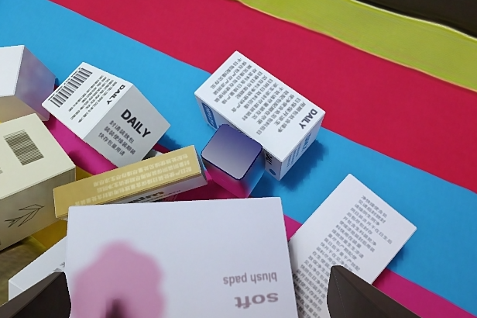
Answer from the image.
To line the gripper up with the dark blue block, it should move eighteen millimetres to the right and five millimetres up.
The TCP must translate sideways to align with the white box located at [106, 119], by fifty-one millimetres to the left.
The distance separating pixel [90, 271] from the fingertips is forty-seven millimetres.
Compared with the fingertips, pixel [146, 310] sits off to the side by twenty millimetres to the left.
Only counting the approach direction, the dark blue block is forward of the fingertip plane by ninety millimetres.
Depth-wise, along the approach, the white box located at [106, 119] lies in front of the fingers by ninety-nine millimetres.
